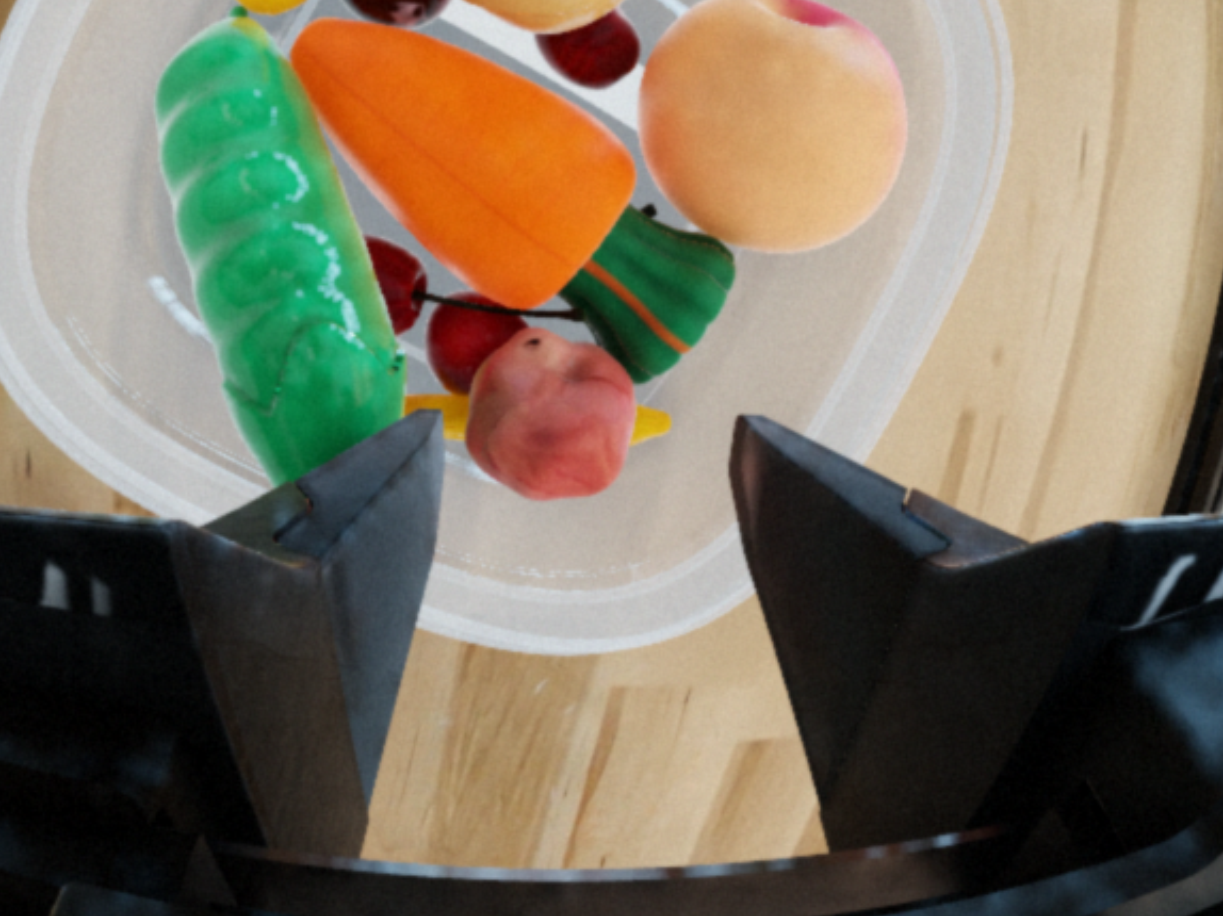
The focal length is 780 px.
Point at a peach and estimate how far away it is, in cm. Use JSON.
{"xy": [821, 154], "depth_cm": 11.8}
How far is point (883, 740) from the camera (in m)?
0.07
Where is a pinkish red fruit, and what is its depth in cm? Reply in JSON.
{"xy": [548, 424], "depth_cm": 12.9}
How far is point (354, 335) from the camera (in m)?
0.11
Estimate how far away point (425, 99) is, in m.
0.12
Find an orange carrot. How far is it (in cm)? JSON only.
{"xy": [480, 192], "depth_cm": 12.5}
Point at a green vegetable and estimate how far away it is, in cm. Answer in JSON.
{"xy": [248, 233], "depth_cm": 11.0}
